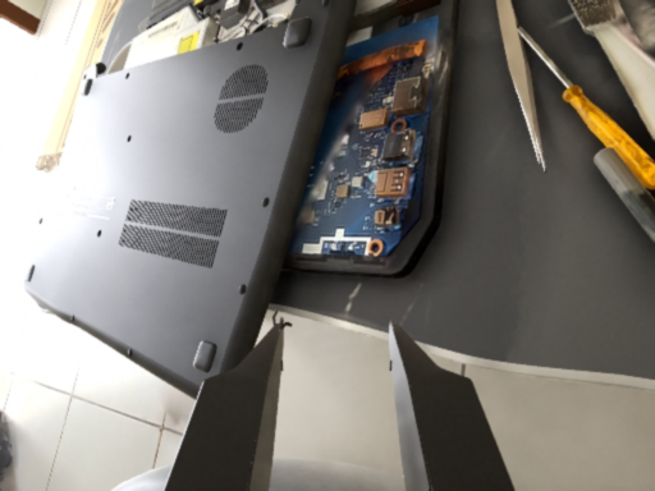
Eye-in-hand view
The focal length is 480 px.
The picture puts the black laptop seen at 160,197 at a depth of 34 cm.
From where the picture was taken, the yellow screwdriver seen at 604,125 is about 18 cm away.
The silver tweezers seen at 514,37 lie at roughly 22 cm from the camera.
Seen from the camera, the grey cylinder seen at 607,164 lies at a depth of 18 cm.
The estimated depth of the surface at 334,191 from the camera is 26 cm.
The distance from the camera to the surface at 205,37 is 38 cm.
